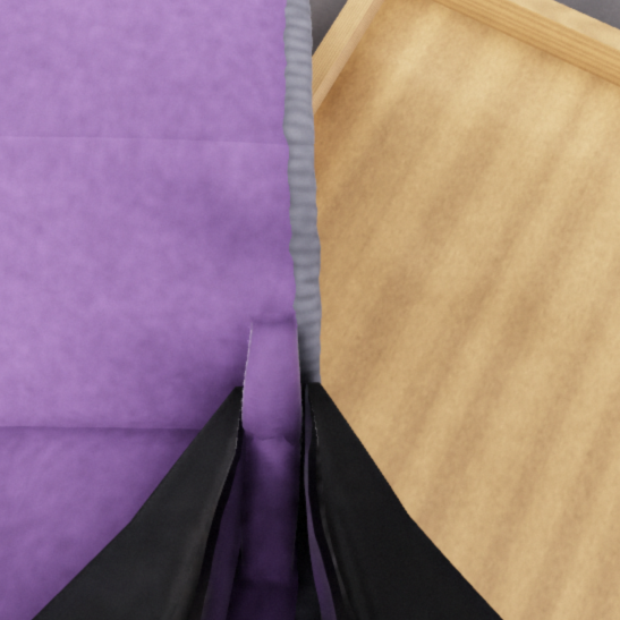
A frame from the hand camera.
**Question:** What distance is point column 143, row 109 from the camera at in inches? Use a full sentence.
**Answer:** The image puts point column 143, row 109 at a depth of 3.6 in.

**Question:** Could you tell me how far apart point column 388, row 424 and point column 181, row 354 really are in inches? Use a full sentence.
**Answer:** Measured point to point, point column 388, row 424 and point column 181, row 354 are 4.1 in apart.

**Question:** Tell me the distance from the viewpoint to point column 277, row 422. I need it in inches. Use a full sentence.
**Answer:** From where the picture was taken, point column 277, row 422 is about 3.8 in away.

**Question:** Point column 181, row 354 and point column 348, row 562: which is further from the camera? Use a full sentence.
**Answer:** Between point column 348, row 562 and point column 181, row 354, the one that lies farther from the camera is point column 181, row 354.

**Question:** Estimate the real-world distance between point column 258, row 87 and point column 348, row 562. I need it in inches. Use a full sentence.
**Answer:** Going straight from point column 258, row 87 to point column 348, row 562 covers 2.9 in.

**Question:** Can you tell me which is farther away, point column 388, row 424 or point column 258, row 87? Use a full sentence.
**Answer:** Measured from the camera, the farther of point column 388, row 424 and point column 258, row 87 is point column 388, row 424.

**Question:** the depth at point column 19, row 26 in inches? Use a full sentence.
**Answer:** The camera sees point column 19, row 26 at a depth of 3.7 in.

